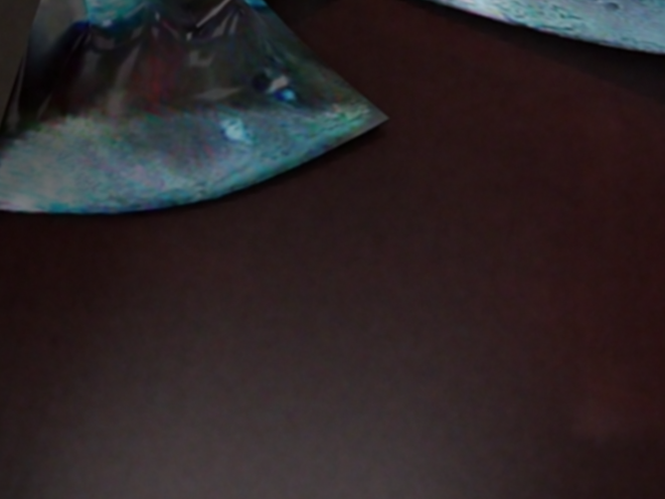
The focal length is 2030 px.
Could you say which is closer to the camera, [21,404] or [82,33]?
[21,404]

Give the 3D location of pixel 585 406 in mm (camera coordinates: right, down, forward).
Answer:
(44, 28, 356)

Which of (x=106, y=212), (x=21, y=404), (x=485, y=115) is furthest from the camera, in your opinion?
(x=485, y=115)

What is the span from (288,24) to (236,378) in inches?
3.65

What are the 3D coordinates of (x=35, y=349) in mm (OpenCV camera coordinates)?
(-52, 17, 354)

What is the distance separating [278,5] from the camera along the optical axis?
1.375ft

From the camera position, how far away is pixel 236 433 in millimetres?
346

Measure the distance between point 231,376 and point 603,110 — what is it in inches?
4.02

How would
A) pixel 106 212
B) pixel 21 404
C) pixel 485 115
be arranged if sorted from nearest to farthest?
pixel 21 404 → pixel 106 212 → pixel 485 115

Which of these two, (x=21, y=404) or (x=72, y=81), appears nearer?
(x=21, y=404)

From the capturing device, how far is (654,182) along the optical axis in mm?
394

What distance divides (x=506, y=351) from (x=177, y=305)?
0.059 metres

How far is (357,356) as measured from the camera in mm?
359

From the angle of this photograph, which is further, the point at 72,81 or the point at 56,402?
the point at 72,81

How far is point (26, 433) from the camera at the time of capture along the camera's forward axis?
342 millimetres

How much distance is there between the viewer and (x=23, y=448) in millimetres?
340

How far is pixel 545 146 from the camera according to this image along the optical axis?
398 millimetres

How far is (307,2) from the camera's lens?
420 mm

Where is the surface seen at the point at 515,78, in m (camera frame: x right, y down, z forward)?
(0.037, -0.034, 0.410)

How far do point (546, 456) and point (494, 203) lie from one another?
0.059m

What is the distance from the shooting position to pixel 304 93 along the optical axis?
1.298 feet

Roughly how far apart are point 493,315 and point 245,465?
0.057 m

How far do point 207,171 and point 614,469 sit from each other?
0.095m
